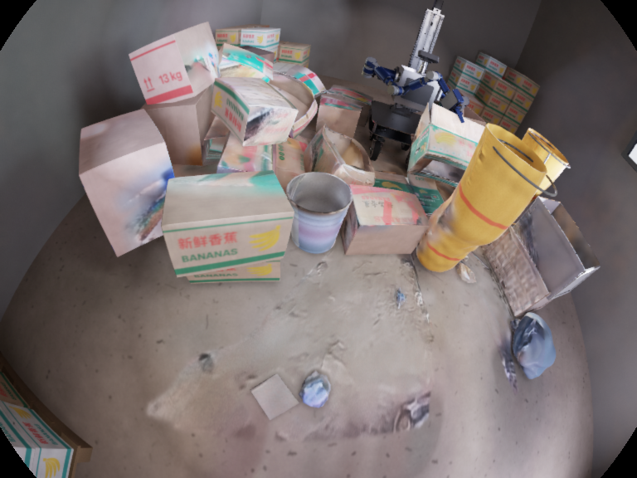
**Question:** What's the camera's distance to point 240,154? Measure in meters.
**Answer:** ~1.058 m

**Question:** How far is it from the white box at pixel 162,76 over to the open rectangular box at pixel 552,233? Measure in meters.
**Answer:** ~2.228 m

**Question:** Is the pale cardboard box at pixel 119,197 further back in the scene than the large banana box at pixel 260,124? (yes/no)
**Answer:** No

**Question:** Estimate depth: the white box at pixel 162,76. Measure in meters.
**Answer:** ~0.935 m

